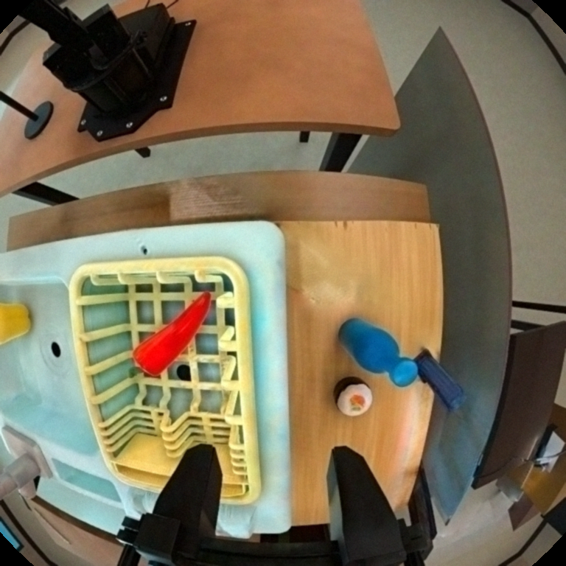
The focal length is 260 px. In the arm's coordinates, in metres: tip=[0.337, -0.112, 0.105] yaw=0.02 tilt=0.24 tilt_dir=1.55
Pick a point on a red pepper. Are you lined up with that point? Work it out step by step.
Red pepper: at (152, 355)
Where the gripper would land: (275, 399)
Offset right in the image: about -0.091 m
Offset up in the image: about 0.020 m
Image right, in the arm's axes = (cos(yaw), sin(yaw)) = (cos(0.02), sin(0.02)) = (1.000, 0.020)
Image up, in the arm's axes = (-sin(yaw), cos(yaw)) = (-0.020, 1.000)
Move = offset right * image right + offset up * image up = -0.091 * (1.000, 0.020) + 0.020 * (-0.020, 1.000) = (-0.091, 0.018) m
Goal = tip + move = (0.337, -0.112) + (-0.091, 0.018) = (0.246, -0.094) m
Length of the move = sqrt((-0.091)^2 + 0.018^2) = 0.093 m
Lined up (within 0.02 m)? 0.093 >= 0.02, so no
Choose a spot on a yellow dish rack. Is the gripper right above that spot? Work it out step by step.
Yellow dish rack: at (158, 454)
Where the gripper would land: (275, 399)
Offset right in the image: about -0.097 m
Offset up in the image: about -0.067 m
Image right, in the arm's axes = (cos(yaw), sin(yaw)) = (cos(0.02), sin(0.02)) = (1.000, 0.020)
Image up, in the arm's axes = (-sin(yaw), cos(yaw)) = (-0.020, 1.000)
Move = offset right * image right + offset up * image up = -0.097 * (1.000, 0.020) + (-0.067) * (-0.020, 1.000) = (-0.096, -0.069) m
Goal = tip + move = (0.337, -0.112) + (-0.096, -0.069) = (0.241, -0.181) m
Length of the move = sqrt((-0.096)^2 + (-0.069)^2) = 0.118 m
Lined up (within 0.02 m)? 0.118 >= 0.02, so no
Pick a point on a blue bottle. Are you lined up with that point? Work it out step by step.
Blue bottle: at (371, 351)
Where the gripper would land: (275, 399)
Offset right in the image: about 0.062 m
Offset up in the image: about 0.029 m
Image right, in the arm's axes = (cos(yaw), sin(yaw)) = (cos(0.02), sin(0.02)) = (1.000, 0.020)
Image up, in the arm's axes = (-sin(yaw), cos(yaw)) = (-0.020, 1.000)
Move = offset right * image right + offset up * image up = 0.062 * (1.000, 0.020) + 0.029 * (-0.020, 1.000) = (0.061, 0.030) m
Goal = tip + move = (0.337, -0.112) + (0.061, 0.030) = (0.398, -0.082) m
Length of the move = sqrt(0.061^2 + 0.030^2) = 0.068 m
Lined up (within 0.02 m)? 0.068 >= 0.02, so no
